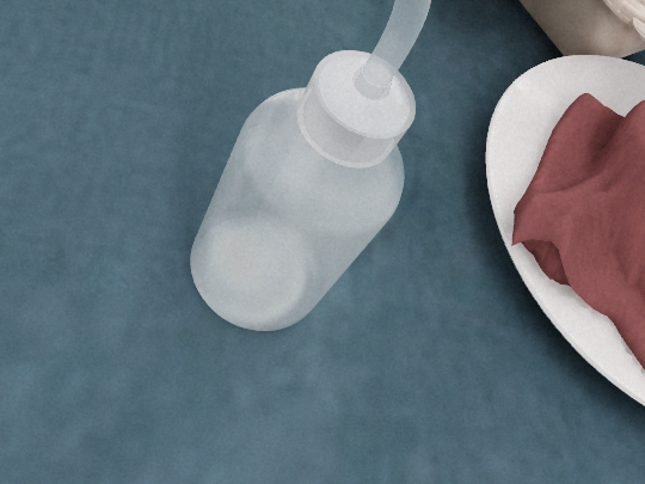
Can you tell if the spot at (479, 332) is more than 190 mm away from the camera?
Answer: yes
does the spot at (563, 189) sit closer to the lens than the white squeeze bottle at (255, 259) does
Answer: no
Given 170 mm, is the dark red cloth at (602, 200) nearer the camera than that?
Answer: no
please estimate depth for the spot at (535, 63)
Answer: Somewhere near 386 mm.
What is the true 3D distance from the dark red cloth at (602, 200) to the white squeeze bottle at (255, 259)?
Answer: Close to 173 mm.
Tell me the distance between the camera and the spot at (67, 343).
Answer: The camera is 230 mm from the spot at (67, 343).
